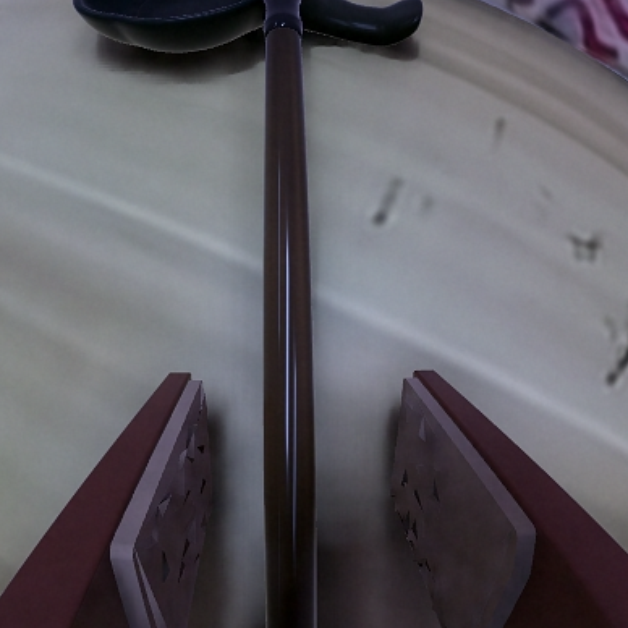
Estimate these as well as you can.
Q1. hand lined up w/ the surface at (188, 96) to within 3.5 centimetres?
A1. no

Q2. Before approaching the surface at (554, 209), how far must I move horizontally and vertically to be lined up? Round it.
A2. 7 centimetres right, 4 centimetres up

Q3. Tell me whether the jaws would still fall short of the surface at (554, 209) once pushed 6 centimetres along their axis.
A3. no

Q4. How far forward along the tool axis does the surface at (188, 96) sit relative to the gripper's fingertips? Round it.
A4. 6 centimetres

